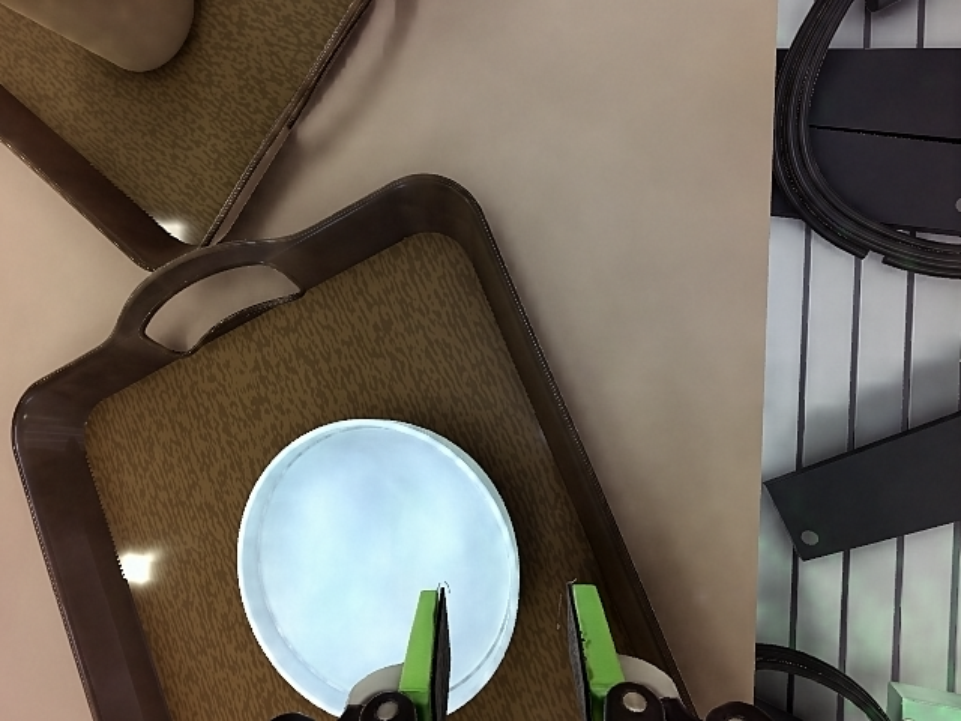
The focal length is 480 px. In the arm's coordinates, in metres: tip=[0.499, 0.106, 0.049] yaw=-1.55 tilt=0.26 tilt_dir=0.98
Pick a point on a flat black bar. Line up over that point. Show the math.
Flat black bar: at (900, 464)
Where the gripper would land: (517, 592)
Error right in the picture ≈ 0.214 m
Error up in the picture ≈ 0.005 m
Picture right, in the arm's axes = (cos(yaw), sin(yaw)) = (cos(-1.55), sin(-1.55)) = (0.021, -1.000)
Picture up, in the arm's axes = (-sin(yaw), cos(yaw)) = (1.000, 0.021)
Move = error right × picture right + error up × picture up = 0.214 × (0.021, -1.000) + 0.005 × (1.000, 0.021) = (0.009, -0.214) m
Goal = tip + move = (0.499, 0.106) + (0.009, -0.214) = (0.508, -0.108) m
Length of the move = √(0.009² + (-0.214)²) = 0.214 m
Lined up before moving (within 0.02 m)? 0.214 ≥ 0.02, so no
